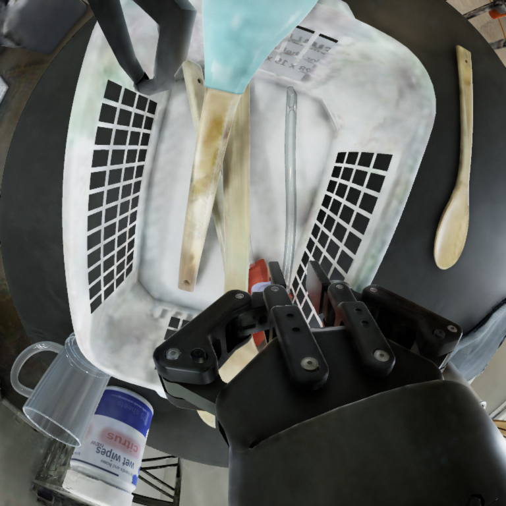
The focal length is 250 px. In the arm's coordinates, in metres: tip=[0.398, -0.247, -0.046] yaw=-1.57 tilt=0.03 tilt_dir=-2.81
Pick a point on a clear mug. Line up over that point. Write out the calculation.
Clear mug: at (79, 382)
Going straight down, the gripper lands at: (288, 263)
Offset right in the image ≈ -0.244 m
Offset up in the image ≈ -0.157 m
Image right, in the arm's axes = (cos(yaw), sin(yaw)) = (cos(-1.57), sin(-1.57)) = (0.001, -1.000)
Image up, in the arm's axes = (-sin(yaw), cos(yaw)) = (1.000, 0.001)
Move = offset right · image right + offset up · image up = -0.244 · (0.001, -1.000) + (-0.157) · (1.000, 0.001) = (-0.157, 0.244) m
Target = tip + move = (0.398, -0.247) + (-0.157, 0.244) = (0.241, -0.003) m
Distance to move = √((-0.157)² + 0.244²) = 0.290 m
Lined up already (within 0.02 m)? 0.290 ≥ 0.02, so no
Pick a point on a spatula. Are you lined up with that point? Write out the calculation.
Spatula: at (292, 219)
Going straight down, the gripper lands at: (288, 263)
Offset right in the image ≈ 0.003 m
Offset up in the image ≈ 0.032 m
Image right, in the arm's axes = (cos(yaw), sin(yaw)) = (cos(-1.57), sin(-1.57)) = (0.001, -1.000)
Image up, in the arm's axes = (-sin(yaw), cos(yaw)) = (1.000, 0.001)
Move = offset right · image right + offset up · image up = 0.003 · (0.001, -1.000) + 0.032 · (1.000, 0.001) = (0.032, -0.003) m
Target = tip + move = (0.398, -0.247) + (0.032, -0.003) = (0.430, -0.250) m
Distance to move = √(0.032² + (-0.003)²) = 0.032 m
Lined up (within 0.02 m)? 0.032 ≥ 0.02, so no
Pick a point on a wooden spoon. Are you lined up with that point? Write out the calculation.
Wooden spoon: at (458, 201)
Going straight down, the gripper lands at: (288, 263)
Offset right in the image ≈ 0.230 m
Offset up in the image ≈ 0.050 m
Image right, in the arm's axes = (cos(yaw), sin(yaw)) = (cos(-1.57), sin(-1.57)) = (0.001, -1.000)
Image up, in the arm's axes = (-sin(yaw), cos(yaw)) = (1.000, 0.001)
Move = offset right · image right + offset up · image up = 0.230 · (0.001, -1.000) + 0.050 · (1.000, 0.001) = (0.050, -0.230) m
Target = tip + move = (0.398, -0.247) + (0.050, -0.230) = (0.448, -0.477) m
Distance to move = √(0.050² + (-0.230)²) = 0.235 m
Lined up (within 0.02 m)? 0.235 ≥ 0.02, so no
